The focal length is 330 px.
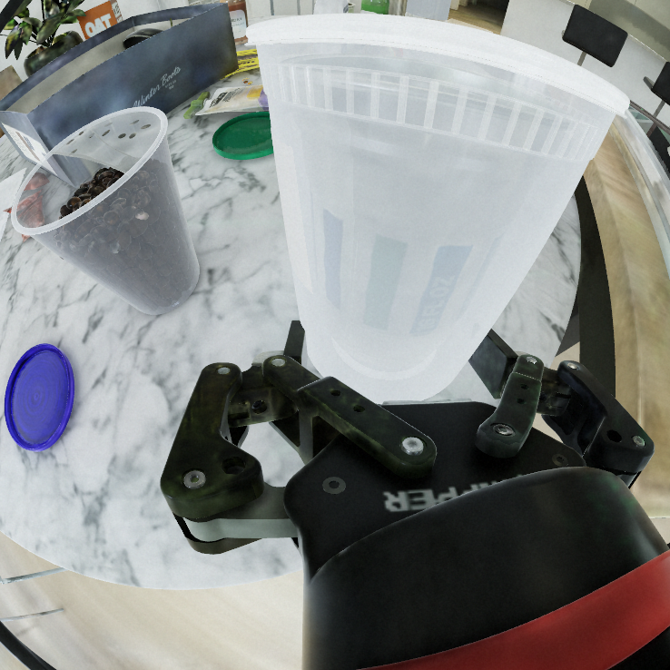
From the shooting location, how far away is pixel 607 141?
0.891ft

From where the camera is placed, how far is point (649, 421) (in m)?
0.141

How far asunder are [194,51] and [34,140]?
9.09 inches

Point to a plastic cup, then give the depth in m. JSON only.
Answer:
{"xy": [123, 223], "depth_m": 0.127}

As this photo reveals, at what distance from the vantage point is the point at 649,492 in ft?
0.405

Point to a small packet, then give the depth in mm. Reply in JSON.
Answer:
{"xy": [226, 101], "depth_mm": 301}

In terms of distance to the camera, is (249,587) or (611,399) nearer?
(611,399)

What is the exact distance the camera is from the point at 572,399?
0.116 m

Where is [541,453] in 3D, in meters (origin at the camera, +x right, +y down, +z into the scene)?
(0.056, 0.033, 0.075)

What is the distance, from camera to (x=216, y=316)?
0.720ft

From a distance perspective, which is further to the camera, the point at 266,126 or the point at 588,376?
the point at 266,126

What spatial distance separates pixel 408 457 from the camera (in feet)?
0.228

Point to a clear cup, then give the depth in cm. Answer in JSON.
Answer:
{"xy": [400, 132], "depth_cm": 5.4}

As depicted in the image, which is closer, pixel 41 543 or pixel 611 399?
pixel 611 399

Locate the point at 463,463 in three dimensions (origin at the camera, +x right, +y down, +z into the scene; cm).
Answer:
(3.2, 3.2, 7.5)

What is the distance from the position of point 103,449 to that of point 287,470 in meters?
0.130

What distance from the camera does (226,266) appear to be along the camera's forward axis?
236mm

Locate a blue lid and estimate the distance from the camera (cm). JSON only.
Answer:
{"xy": [41, 377], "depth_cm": 19.1}

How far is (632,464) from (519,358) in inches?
2.43

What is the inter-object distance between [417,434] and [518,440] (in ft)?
0.085

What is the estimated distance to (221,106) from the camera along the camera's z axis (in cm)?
30.2
